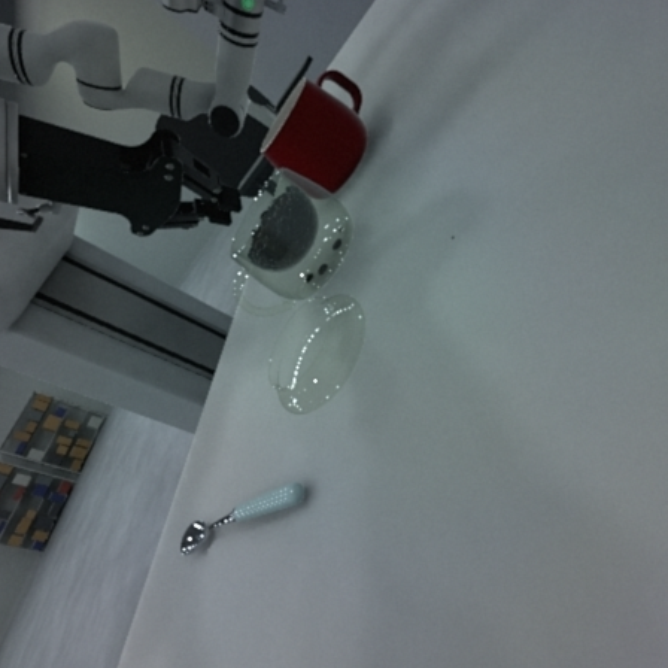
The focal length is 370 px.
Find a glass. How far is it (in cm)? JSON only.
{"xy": [298, 248], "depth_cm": 27.8}
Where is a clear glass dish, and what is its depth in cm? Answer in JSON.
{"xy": [330, 354], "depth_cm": 22.3}
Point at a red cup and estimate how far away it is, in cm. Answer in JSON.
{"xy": [312, 127], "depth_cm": 34.3}
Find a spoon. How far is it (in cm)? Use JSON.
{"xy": [285, 500], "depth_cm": 21.1}
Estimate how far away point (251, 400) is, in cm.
34.0
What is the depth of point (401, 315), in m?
0.212
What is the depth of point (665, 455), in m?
0.096
